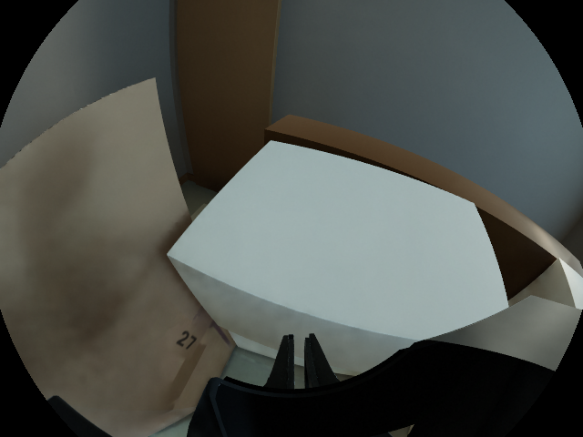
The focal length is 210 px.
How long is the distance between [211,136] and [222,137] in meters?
0.116

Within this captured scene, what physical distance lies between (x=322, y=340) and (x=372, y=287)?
7.0 cm

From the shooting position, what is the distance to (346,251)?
168mm

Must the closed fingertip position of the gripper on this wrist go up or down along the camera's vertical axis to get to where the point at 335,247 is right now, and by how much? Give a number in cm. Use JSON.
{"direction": "up", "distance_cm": 4.3}

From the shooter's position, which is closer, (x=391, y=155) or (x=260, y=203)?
(x=260, y=203)

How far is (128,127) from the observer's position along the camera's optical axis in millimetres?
102

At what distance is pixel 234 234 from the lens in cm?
16.9

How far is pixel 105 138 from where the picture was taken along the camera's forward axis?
8.7 cm

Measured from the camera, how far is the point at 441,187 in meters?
0.288

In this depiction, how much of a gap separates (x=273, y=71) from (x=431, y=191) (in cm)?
119.4

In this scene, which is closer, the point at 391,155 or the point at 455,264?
the point at 455,264

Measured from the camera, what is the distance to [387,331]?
12.1 centimetres

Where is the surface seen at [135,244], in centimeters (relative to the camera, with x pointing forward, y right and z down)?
(13.5, -12.5, 2.1)

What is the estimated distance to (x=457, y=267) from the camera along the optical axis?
163 mm

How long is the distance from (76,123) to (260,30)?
1.305m

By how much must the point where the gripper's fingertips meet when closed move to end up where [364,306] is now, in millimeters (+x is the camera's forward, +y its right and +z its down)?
(35, 48, -4)

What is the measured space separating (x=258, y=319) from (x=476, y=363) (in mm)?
188

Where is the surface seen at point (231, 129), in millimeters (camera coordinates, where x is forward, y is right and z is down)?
(1421, -442, -658)

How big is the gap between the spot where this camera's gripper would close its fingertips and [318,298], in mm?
42

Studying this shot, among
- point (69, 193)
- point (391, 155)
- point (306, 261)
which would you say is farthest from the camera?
point (391, 155)

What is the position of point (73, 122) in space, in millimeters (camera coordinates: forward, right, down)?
(62, -121, -53)

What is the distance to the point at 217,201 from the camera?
0.194m

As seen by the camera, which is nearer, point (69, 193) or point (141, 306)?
point (69, 193)

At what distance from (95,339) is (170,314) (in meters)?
0.102

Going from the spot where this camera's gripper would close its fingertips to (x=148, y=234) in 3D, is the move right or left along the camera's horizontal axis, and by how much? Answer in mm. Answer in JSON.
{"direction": "left", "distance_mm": 124}

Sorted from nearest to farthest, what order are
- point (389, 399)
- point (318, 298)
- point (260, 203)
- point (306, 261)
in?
point (389, 399), point (318, 298), point (306, 261), point (260, 203)

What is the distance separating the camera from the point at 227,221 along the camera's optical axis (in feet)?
0.585
